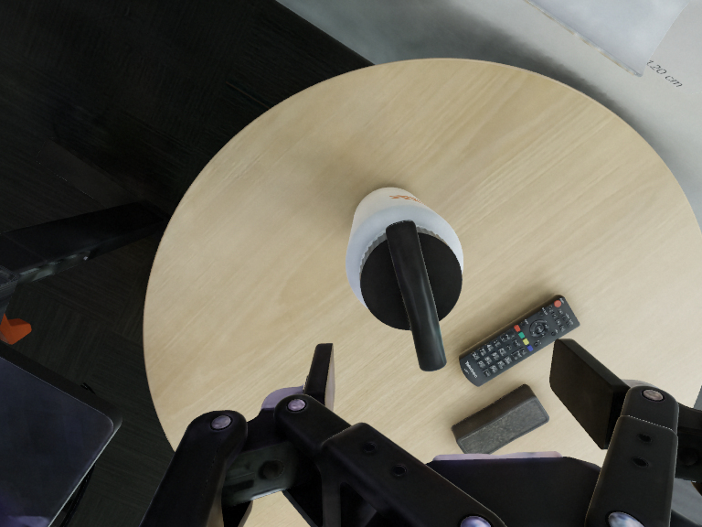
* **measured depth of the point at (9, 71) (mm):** 1098
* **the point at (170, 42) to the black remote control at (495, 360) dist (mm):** 1096
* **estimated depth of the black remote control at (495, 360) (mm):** 505
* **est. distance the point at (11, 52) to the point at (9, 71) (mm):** 47
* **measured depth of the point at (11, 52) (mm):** 1086
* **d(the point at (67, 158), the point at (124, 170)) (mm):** 131
